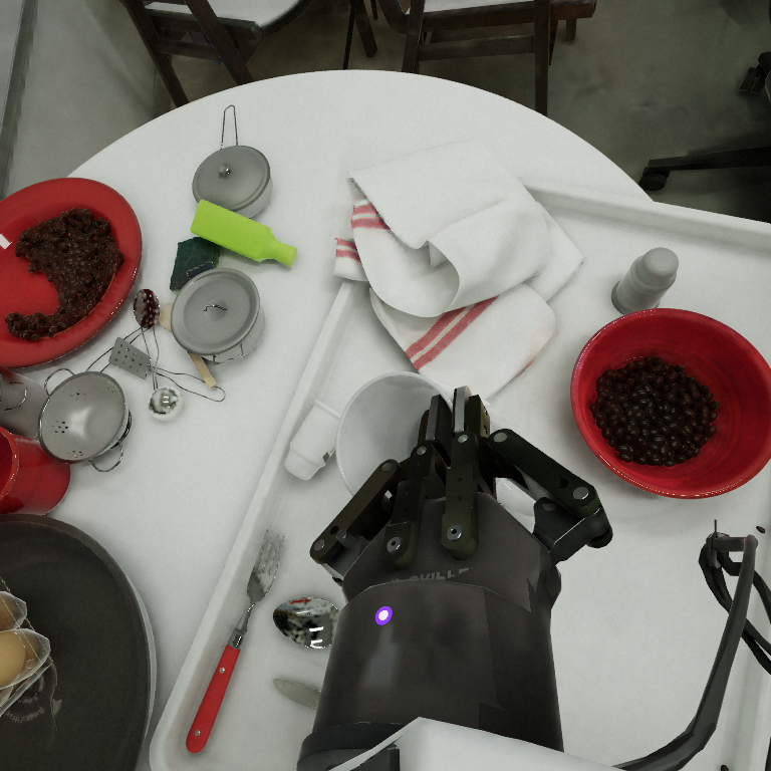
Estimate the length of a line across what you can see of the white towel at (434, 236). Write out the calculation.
Actual size ≈ 25.7 cm
Edges: (371, 164), (538, 355)
Size in the image = √((538 − 371)² + (355 − 164)²) = 254 px
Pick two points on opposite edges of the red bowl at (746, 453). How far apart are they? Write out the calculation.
Actual size ≈ 16.3 cm
Edges: (670, 308), (670, 497)
Size in the image = 497 − 308 = 189 px
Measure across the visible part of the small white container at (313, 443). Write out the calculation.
Actual size ≈ 7.1 cm
Edges: (296, 475), (333, 409)
Size in the image = √((333 − 296)² + (475 − 409)²) = 76 px
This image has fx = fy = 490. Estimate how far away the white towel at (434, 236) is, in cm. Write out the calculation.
Distance = focal length × actual size / size in the image = 490 × 25.7 / 254 = 49.6 cm
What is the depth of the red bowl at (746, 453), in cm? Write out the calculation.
Distance = focal length × actual size / size in the image = 490 × 16.3 / 189 = 42.3 cm
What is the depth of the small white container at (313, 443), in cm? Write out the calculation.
Distance = focal length × actual size / size in the image = 490 × 7.1 / 76 = 45.8 cm
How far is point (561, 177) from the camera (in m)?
0.55
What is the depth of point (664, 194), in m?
1.33
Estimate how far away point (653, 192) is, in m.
1.34
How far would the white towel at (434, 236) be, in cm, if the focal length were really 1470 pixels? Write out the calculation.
Distance = focal length × actual size / size in the image = 1470 × 25.7 / 254 = 148.7 cm
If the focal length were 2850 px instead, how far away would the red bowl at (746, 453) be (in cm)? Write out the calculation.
Distance = focal length × actual size / size in the image = 2850 × 16.3 / 189 = 245.8 cm
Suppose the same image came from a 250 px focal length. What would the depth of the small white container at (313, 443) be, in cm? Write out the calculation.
Distance = focal length × actual size / size in the image = 250 × 7.1 / 76 = 23.4 cm
